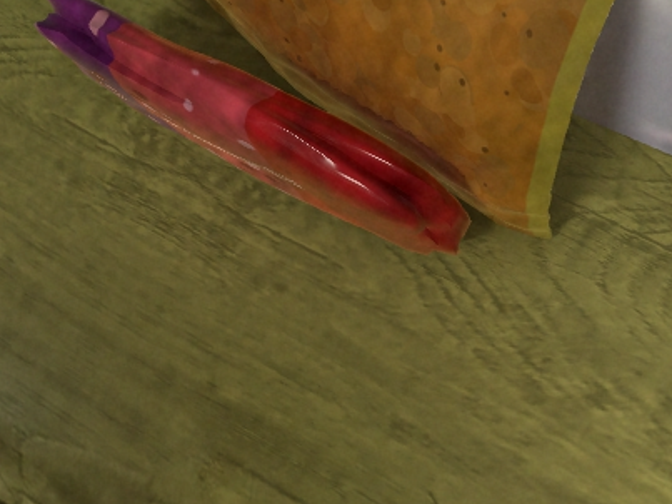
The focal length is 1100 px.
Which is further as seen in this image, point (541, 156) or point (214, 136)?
point (214, 136)

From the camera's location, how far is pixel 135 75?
336 millimetres

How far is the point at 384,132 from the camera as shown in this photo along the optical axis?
0.352m

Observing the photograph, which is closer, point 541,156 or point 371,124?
point 541,156

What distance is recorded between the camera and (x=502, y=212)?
33.8cm

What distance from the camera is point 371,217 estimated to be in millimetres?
329

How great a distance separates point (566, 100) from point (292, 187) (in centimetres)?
11.6

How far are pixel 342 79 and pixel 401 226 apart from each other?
49mm

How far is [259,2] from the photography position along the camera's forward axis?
33.8 cm

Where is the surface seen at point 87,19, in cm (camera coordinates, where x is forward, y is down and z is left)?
(33.7, -7.3, 7.7)

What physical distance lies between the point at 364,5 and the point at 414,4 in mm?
19

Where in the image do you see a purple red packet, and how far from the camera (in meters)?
(347,189), 0.308 meters

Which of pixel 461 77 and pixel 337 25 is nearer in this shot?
pixel 461 77

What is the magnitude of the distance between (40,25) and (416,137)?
0.423 feet

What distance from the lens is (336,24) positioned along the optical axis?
1.028 ft

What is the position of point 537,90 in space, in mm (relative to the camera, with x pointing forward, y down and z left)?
(273, -40, -50)

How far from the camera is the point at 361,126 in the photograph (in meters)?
0.389

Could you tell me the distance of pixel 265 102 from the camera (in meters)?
0.316
